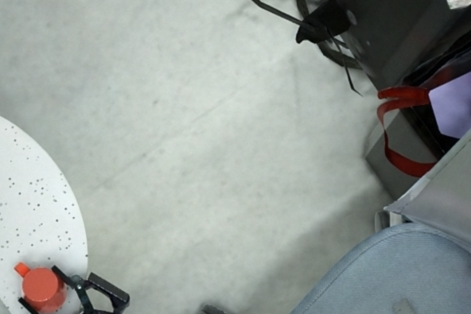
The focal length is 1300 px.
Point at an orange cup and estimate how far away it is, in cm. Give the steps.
Pixel: (50, 295)
Edges: (17, 263), (60, 306)
Size in pixels = sqrt((60 - 17)^2 + (306 - 263)^2) = 61 px
Real size ≈ 7.7 cm
Distance from the camera = focal length * real size / size in pixels = 1300 * 7.7 / 61 = 164.1 cm
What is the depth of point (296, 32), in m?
2.389
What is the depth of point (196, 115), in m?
2.342
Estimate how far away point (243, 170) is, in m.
2.344
